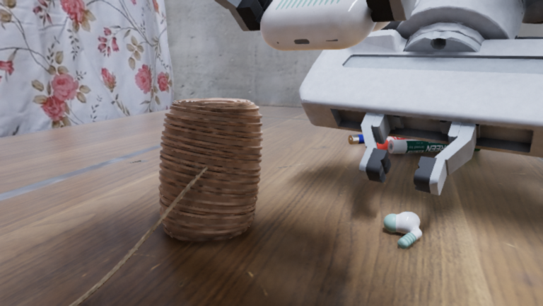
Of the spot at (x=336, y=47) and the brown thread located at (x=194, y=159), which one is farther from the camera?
the brown thread located at (x=194, y=159)
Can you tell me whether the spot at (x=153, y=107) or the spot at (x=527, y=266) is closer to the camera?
the spot at (x=527, y=266)
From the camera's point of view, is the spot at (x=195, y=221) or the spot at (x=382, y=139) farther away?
the spot at (x=382, y=139)
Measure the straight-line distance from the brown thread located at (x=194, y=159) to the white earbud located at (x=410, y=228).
0.144m
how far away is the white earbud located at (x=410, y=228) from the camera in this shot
0.239m
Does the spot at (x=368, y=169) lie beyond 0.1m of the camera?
yep
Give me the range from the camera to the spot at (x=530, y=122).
0.214m
